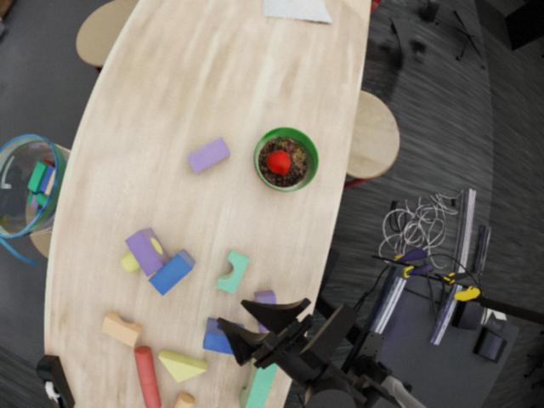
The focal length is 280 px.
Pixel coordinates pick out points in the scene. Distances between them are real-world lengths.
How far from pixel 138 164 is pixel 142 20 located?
0.363 meters

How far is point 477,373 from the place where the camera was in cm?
79.3

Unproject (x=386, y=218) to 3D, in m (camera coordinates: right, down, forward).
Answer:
(0.728, 0.089, 1.689)

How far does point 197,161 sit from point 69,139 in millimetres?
1440

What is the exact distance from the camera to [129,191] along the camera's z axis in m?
0.513

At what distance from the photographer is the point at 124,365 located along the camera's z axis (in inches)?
19.36

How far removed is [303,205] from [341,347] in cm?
143.3

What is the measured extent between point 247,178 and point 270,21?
39.0 centimetres

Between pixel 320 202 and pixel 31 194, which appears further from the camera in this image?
pixel 31 194

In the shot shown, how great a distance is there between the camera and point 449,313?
738 mm

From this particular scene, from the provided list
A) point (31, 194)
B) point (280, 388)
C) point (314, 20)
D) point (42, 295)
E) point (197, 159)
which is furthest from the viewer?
point (42, 295)

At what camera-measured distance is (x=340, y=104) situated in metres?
0.598

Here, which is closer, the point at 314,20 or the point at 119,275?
the point at 119,275

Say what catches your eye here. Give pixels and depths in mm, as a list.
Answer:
- purple block (140, 243): 442 mm
- black tape dispenser (48, 364): 417 mm
- green arch block (238, 265): 508 mm
- red toy (276, 166): 499 mm
- green bowl (270, 135): 514 mm

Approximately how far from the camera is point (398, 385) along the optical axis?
48.8 cm

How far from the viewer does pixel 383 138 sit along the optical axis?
95.4 cm

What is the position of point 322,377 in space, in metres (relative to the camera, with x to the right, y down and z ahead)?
(0.066, 0.227, 0.314)

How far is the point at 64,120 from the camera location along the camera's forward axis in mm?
1370
